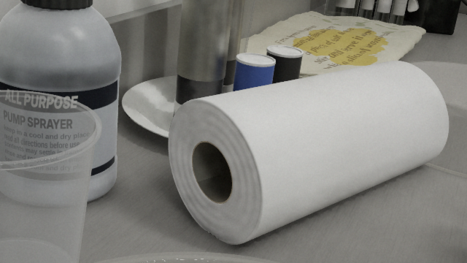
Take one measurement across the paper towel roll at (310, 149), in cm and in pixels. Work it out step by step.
Physical span ≈ 11.1 cm
Endpoints: (297, 78), (322, 208)
Span in pixels = √((322 − 297)² + (208 − 78)²) = 132 px
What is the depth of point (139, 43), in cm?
72.5
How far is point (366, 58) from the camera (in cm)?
99.3
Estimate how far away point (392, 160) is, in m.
0.562
